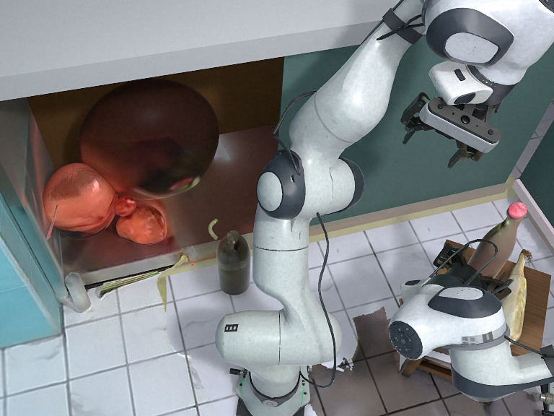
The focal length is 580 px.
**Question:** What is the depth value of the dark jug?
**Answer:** approximately 1.50 meters

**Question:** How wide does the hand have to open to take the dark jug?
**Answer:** approximately 0.09 meters

